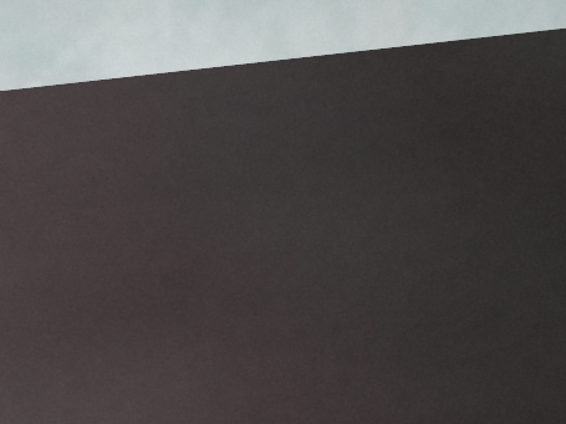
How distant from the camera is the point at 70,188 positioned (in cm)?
84.1

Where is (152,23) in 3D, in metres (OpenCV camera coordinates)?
(-0.064, -0.093, 0.837)

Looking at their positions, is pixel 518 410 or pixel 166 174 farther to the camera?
pixel 166 174

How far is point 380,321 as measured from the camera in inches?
31.01

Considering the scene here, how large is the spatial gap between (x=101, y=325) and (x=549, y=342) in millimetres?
209

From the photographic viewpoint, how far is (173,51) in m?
0.858

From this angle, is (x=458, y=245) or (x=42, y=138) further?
(x=42, y=138)

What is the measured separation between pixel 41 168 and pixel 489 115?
22.5 cm

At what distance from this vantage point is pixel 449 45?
0.866m

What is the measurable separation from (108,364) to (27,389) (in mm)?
39

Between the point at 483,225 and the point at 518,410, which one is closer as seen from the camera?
the point at 518,410

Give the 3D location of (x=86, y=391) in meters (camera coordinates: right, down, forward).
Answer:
(-0.091, 0.083, 0.782)

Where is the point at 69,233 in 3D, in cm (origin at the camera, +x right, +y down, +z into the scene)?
(-10.4, 1.0, 82.7)

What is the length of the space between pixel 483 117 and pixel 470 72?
28 millimetres

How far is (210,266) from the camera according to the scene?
81.1cm

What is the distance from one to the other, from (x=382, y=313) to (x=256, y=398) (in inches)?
2.81

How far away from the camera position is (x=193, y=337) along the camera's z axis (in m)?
0.792

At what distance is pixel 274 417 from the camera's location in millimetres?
767

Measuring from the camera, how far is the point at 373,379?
0.772 meters

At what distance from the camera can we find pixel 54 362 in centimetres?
79.1

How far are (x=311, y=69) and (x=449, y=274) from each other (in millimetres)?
139
